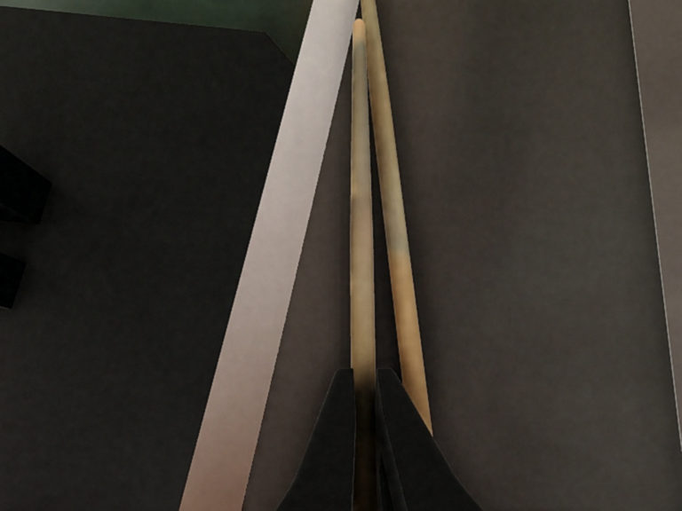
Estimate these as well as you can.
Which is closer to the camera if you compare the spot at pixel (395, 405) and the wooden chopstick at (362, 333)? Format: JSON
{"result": "spot at pixel (395, 405)"}
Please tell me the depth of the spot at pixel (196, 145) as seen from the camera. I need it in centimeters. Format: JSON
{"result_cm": 56.5}
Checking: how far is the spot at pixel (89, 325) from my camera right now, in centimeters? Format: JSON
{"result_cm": 50.9}
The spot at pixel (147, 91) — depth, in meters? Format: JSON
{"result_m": 0.587}
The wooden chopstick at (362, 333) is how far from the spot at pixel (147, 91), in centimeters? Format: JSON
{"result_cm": 57.7}
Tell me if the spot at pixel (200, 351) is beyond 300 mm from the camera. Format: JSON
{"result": true}
